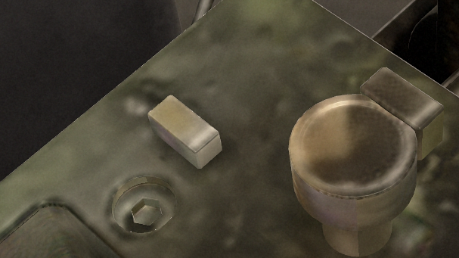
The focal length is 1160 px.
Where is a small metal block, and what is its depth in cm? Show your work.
Position in the image: (181, 133)
Opposite edges: (155, 106), (215, 156)
Size in pixels = sqrt((215 - 155)**2 + (156 - 106)**2) = 78 px
Real size ~ 2.0 cm
Distance from the camera = focal length * real size / size in pixels = 1160 * 2.0 / 78 = 29.7 cm
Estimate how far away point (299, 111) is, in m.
0.306
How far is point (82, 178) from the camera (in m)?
0.303
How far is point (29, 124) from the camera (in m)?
0.513
